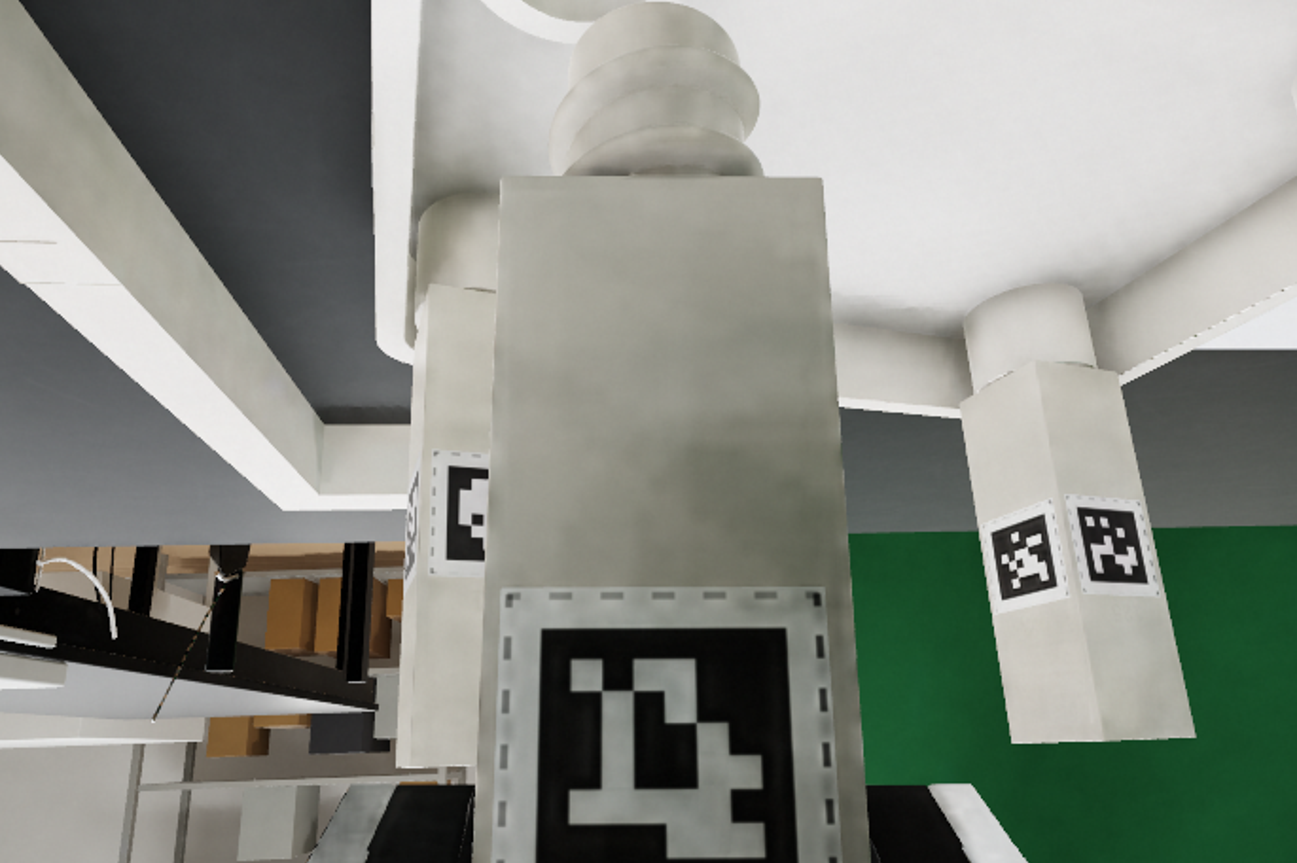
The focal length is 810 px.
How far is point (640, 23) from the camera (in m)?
0.09
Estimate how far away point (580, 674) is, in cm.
6.4
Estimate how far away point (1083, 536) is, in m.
0.21
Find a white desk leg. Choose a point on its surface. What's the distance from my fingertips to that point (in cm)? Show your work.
Where the fingertips would meet: pixel (659, 845), depth ≈ 8.1 cm
White desk leg: pixel (673, 547), depth ≈ 6.7 cm
Ahead = object depth − fingertip depth = 6.7 − 8.1 = -1.4 cm
Right of the fingertips ≈ 0.1 cm
Down from the fingertips ≈ -3.0 cm
Total distance = √(ahead² + right² + down²) = √((-1.4)² + 0.1² + (-3.0)²) = 3.3 cm
